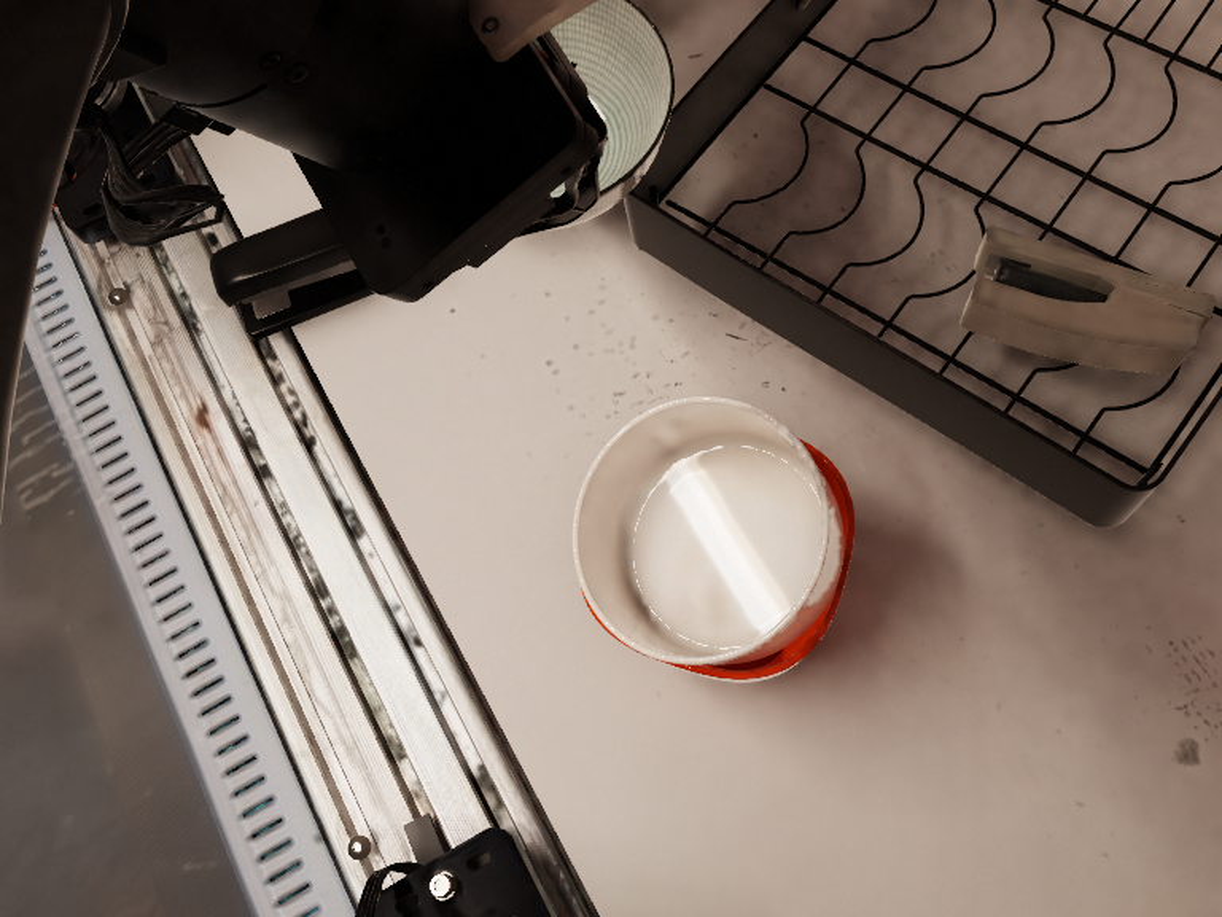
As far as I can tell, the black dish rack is 58.4 cm from the camera.
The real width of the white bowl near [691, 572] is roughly 11.0 cm.
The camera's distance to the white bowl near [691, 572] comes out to 48.7 cm.
